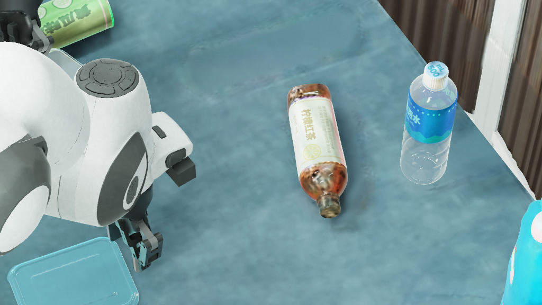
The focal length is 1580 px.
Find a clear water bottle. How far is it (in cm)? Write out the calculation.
Location: (429, 153)
Edge pixels: (404, 126), (452, 132)
Apparent size = sqrt((452 - 404)**2 + (132 - 126)**2) = 48 px
Actual size ~ 6.1 cm
Distance = focal length * actual size / apparent size = 1580 * 6.1 / 48 = 200.8 cm
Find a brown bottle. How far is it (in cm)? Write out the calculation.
Location: (302, 109)
Edge pixels: (293, 145), (339, 136)
Apparent size = sqrt((339 - 293)**2 + (145 - 136)**2) = 47 px
Actual size ~ 6.2 cm
Distance = focal length * actual size / apparent size = 1580 * 6.2 / 47 = 208.4 cm
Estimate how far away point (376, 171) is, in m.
2.12
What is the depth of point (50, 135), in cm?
141.9
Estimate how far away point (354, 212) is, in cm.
208.2
